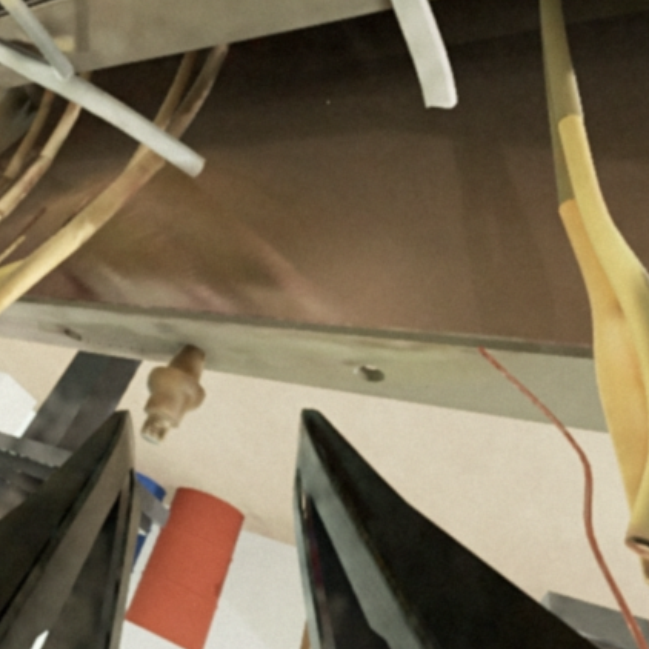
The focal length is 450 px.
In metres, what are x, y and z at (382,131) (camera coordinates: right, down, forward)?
(0.026, -0.107, 0.250)

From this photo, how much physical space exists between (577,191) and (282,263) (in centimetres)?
10.1

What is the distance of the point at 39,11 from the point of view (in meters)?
0.219

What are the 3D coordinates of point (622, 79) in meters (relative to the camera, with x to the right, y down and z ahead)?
(0.133, -0.119, 0.245)

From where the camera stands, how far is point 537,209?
0.628 feet

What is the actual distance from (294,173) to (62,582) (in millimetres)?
218

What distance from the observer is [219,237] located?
210 millimetres

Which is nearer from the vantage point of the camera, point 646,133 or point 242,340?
point 242,340

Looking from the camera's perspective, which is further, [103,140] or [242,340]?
[103,140]

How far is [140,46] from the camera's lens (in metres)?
0.226

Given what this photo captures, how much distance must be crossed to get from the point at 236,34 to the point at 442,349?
18.7 centimetres

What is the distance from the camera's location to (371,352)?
0.561ft

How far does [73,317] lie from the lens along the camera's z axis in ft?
0.663

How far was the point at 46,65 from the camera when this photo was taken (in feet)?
0.509

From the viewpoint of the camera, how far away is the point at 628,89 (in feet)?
0.780

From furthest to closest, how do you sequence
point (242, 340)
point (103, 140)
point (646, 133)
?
point (103, 140), point (646, 133), point (242, 340)

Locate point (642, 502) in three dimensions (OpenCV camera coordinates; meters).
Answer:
(0.053, 0.031, 0.100)

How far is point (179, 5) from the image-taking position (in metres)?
0.209

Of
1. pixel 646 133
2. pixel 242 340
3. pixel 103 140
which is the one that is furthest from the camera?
pixel 103 140

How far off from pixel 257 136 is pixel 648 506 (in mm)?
253

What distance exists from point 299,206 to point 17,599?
7.68 inches

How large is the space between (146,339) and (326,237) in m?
0.097

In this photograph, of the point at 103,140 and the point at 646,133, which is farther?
the point at 103,140
